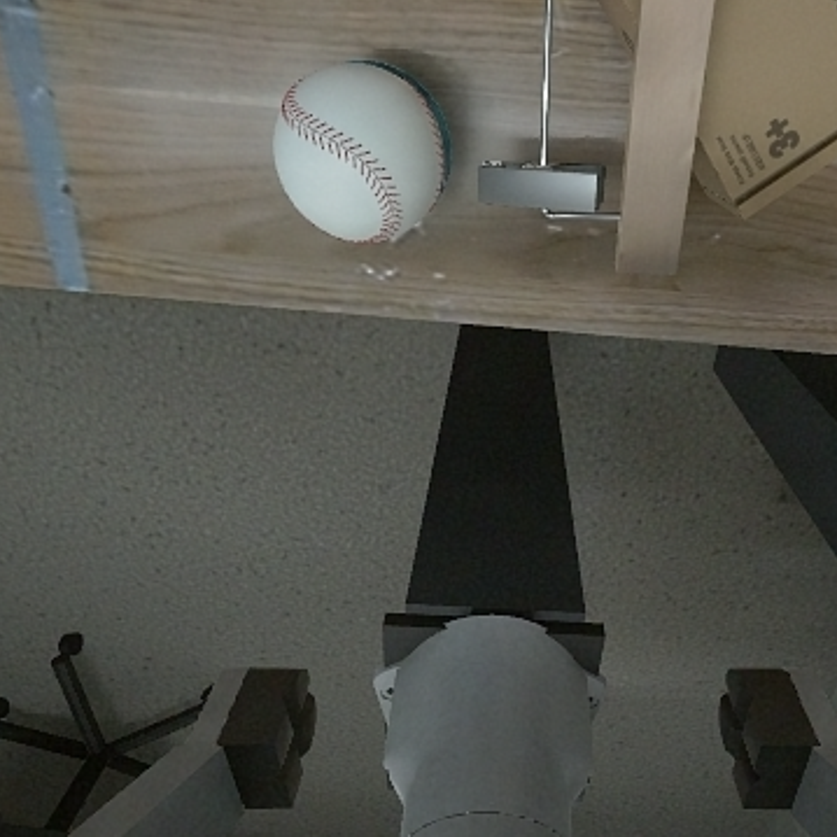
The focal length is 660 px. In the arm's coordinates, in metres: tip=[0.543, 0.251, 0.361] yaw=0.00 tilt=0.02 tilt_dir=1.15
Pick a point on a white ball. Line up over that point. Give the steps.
White ball: pixel (346, 180)
Where the gripper would land: (513, 270)
Gap right in the picture ≈ -0.066 m
Gap up in the picture ≈ 0.064 m
Picture right, in the arm's axes = (cos(yaw), sin(yaw)) = (cos(0.00), sin(0.00)) = (1.000, 0.000)
Picture up, in the arm's axes = (-sin(yaw), cos(yaw)) = (0.000, 1.000)
Move = gap right × picture right + gap up × picture up = -0.066 × (1.000, 0.000) + 0.064 × (0.000, 1.000) = (-0.066, 0.064) m
Goal = tip + move = (0.543, 0.251) + (-0.066, 0.064) = (0.477, 0.315) m
Distance to move = √((-0.066)² + 0.064²) = 0.092 m
Lined up before moving (within 0.02 m)? 0.092 ≥ 0.02, so no
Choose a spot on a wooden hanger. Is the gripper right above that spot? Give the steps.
Wooden hanger: pixel (653, 85)
Where the gripper would land: (513, 270)
Gap right in the picture ≈ 0.057 m
Gap up in the picture ≈ 0.097 m
Picture right, in the arm's axes = (cos(yaw), sin(yaw)) = (cos(0.00), sin(0.00)) = (1.000, 0.000)
Picture up, in the arm's axes = (-sin(yaw), cos(yaw)) = (0.000, 1.000)
Move = gap right × picture right + gap up × picture up = 0.057 × (1.000, 0.000) + 0.097 × (0.000, 1.000) = (0.057, 0.097) m
Goal = tip + move = (0.543, 0.251) + (0.057, 0.097) = (0.600, 0.348) m
Distance to move = √(0.057² + 0.097²) = 0.113 m
Lined up (within 0.02 m)? 0.113 ≥ 0.02, so no
